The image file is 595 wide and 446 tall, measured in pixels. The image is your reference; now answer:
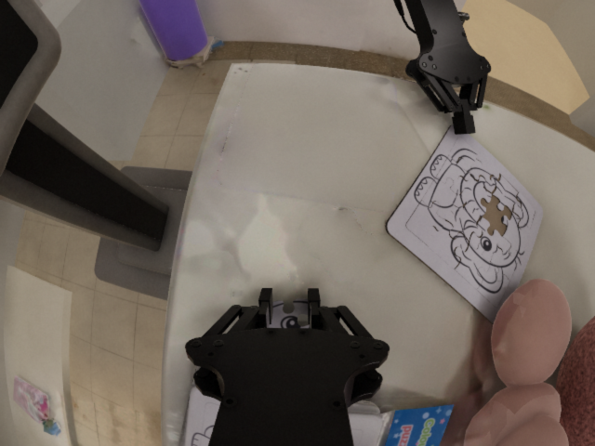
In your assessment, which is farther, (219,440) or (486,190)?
(486,190)

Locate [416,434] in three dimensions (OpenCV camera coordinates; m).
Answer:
(0.088, 0.157, 0.144)

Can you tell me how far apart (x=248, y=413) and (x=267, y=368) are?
0.079 feet

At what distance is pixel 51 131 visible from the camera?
0.327 meters

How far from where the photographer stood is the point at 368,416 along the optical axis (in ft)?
0.485

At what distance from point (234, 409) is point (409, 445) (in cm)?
16.4

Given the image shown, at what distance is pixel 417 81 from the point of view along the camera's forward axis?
0.195 metres

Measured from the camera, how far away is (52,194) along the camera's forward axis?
36.0 centimetres

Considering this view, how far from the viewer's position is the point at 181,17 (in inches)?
41.09

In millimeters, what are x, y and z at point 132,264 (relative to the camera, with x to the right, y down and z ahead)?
(-589, 148, 833)

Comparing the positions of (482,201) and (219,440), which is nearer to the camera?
(219,440)

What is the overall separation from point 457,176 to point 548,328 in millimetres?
147

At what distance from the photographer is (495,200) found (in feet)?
0.653

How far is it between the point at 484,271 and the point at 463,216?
0.049m

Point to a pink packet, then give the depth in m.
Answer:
(46,396), 0.859 m

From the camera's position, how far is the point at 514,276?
180 mm

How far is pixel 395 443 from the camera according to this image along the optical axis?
14.2 cm

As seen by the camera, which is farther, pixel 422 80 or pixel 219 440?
pixel 422 80

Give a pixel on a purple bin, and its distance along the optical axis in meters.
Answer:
(177,26), 1.080 meters
